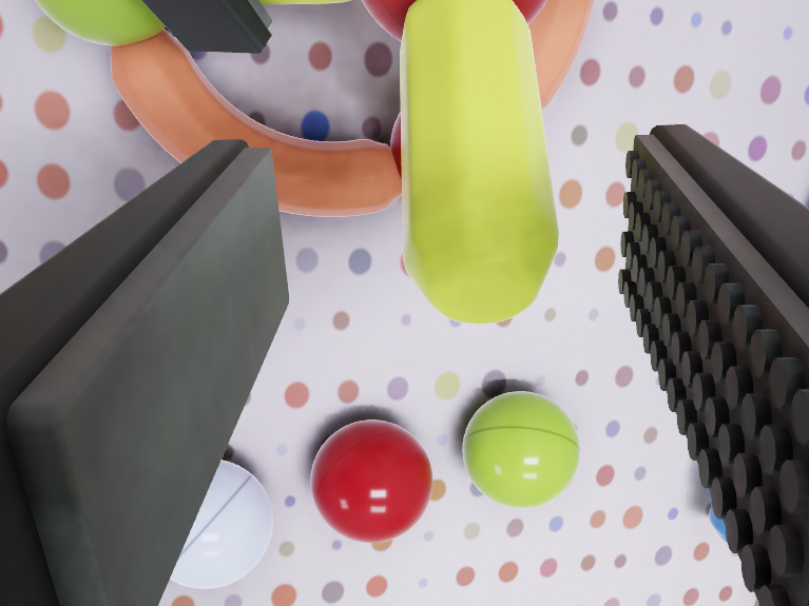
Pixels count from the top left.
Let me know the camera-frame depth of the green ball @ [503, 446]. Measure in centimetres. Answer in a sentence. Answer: The depth is 24.7cm.
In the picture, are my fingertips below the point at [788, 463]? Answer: No.
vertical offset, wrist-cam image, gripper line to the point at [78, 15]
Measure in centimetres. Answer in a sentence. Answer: Move 1.5cm up.
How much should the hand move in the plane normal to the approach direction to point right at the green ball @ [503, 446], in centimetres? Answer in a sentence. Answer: Move 1.6cm to the right and 10.0cm down.
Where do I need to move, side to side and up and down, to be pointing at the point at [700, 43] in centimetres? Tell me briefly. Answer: 7.2cm to the right and 0.0cm up, roughly.
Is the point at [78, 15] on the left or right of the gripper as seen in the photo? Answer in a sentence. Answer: For the point at [78, 15], it's left.
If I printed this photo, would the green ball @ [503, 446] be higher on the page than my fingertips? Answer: No.
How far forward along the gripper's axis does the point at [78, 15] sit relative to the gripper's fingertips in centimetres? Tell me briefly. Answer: Approximately 8.6cm.
